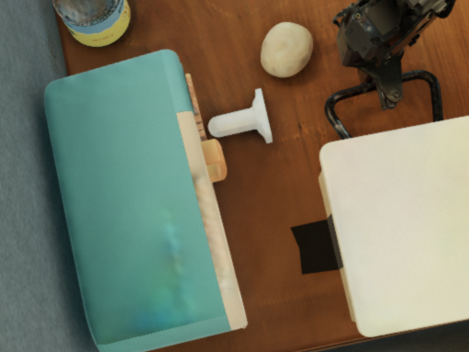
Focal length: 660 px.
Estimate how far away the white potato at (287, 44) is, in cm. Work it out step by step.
True size ≈ 5.2 cm
Edges: (279, 77), (293, 23)
Apparent size = √((293 − 279)² + (77 − 23)²) = 56 px
Depth = focal length × true size / apparent size = 660 × 5.2 / 56 = 61.3 cm
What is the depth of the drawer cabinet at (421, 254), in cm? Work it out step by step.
True size ≈ 14.6 cm
Edges: (398, 129), (435, 325)
Apparent size = √((435 − 398)² + (325 − 129)²) = 199 px
Depth = focal length × true size / apparent size = 660 × 14.6 / 199 = 48.4 cm
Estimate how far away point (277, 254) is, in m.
0.594
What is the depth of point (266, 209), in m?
0.603
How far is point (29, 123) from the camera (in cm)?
48.2
